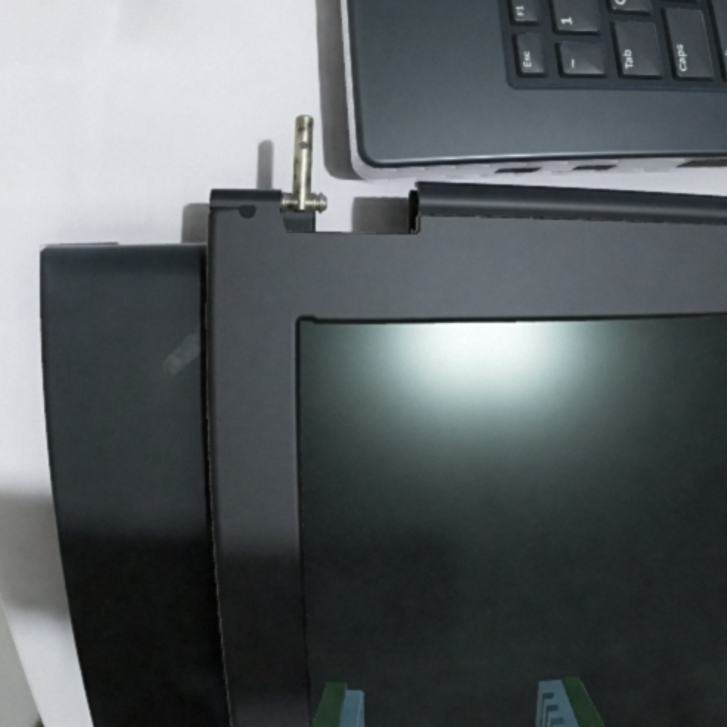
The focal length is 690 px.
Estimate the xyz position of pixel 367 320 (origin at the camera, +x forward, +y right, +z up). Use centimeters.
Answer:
(16.0, 0.1, 1.0)

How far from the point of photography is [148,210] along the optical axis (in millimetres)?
194

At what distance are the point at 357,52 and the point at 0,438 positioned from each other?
15.7 cm

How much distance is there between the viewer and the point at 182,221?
0.195 m

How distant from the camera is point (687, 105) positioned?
178 mm

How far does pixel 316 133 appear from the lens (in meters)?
0.196

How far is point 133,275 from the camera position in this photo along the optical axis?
163 millimetres

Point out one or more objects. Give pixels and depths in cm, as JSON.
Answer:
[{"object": "black plastic screen bezel", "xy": [475, 241], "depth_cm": 16.0}]

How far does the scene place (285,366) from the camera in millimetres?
159

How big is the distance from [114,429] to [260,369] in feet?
0.141

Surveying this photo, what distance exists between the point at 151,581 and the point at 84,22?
165mm

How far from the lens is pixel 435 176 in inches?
7.66

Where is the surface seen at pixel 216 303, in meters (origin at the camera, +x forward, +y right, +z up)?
(0.155, -0.034, 0.013)

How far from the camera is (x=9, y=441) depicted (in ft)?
0.643

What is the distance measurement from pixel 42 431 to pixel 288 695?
0.345 ft
